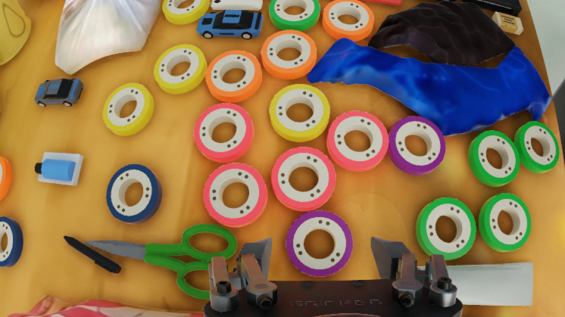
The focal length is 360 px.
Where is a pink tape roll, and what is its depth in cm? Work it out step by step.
Location: (347, 125)
Opposite edges: (326, 141), (388, 141)
Size in pixels = 388 − 326 = 62 px
Physical size ≈ 5.3 cm
Depth = focal length × physical size / size in pixels = 360 × 5.3 / 62 = 30.8 cm
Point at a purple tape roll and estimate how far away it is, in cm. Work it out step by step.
Location: (298, 238)
Opposite edges: (286, 243), (352, 243)
Size in pixels = 352 − 286 = 66 px
Physical size ≈ 5.2 cm
Depth = focal length × physical size / size in pixels = 360 × 5.2 / 66 = 28.4 cm
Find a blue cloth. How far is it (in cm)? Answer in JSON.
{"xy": [519, 80], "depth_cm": 31.3}
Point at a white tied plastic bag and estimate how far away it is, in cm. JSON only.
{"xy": [129, 3], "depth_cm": 29.8}
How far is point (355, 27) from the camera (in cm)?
32.9
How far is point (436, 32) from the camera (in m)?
0.315
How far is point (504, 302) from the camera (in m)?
0.267
